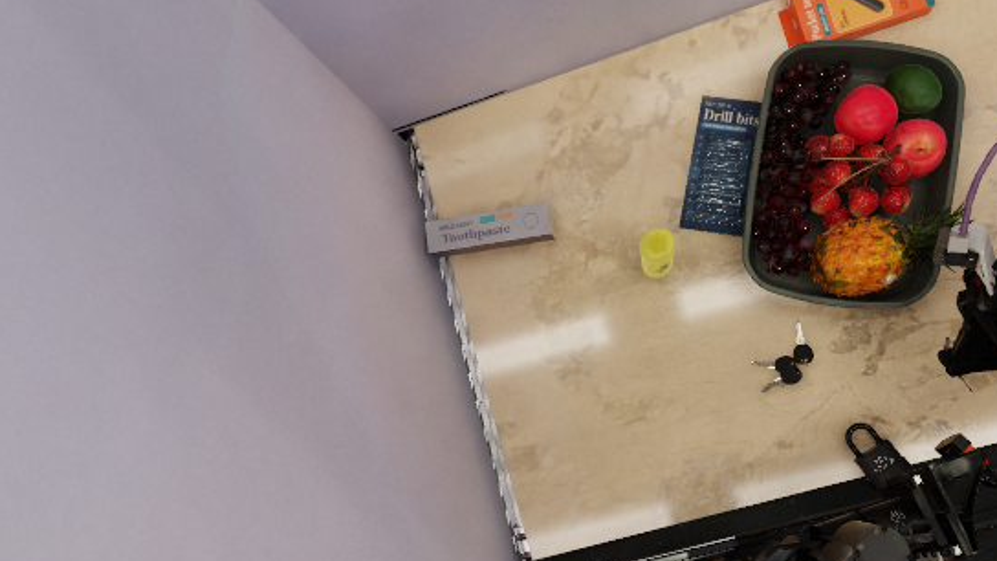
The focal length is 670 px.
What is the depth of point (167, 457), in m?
0.398
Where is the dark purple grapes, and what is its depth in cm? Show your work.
Position in the image: (794, 87)
Endpoints: (772, 271), (816, 62)
Span in the image = sqrt((816 - 772)**2 + (271 - 62)**2) = 214 px
Physical span ~ 29.3 cm
Distance = focal length * physical span / span in the image = 670 * 29.3 / 214 = 91.7 cm
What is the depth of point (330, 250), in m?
0.708
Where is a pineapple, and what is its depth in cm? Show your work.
Position in the image: (882, 253)
Endpoints: (884, 218), (893, 280)
Span in the image = sqrt((893 - 884)**2 + (280 - 218)**2) = 63 px
Physical span ~ 8.1 cm
Distance = focal length * physical span / span in the image = 670 * 8.1 / 63 = 86.1 cm
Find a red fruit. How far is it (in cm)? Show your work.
Position in the image: (869, 120)
Endpoints: (843, 99), (890, 130)
Span in the image = sqrt((890 - 843)**2 + (130 - 99)**2) = 56 px
Physical span ~ 7.4 cm
Distance = focal length * physical span / span in the image = 670 * 7.4 / 56 = 88.5 cm
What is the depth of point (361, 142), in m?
0.906
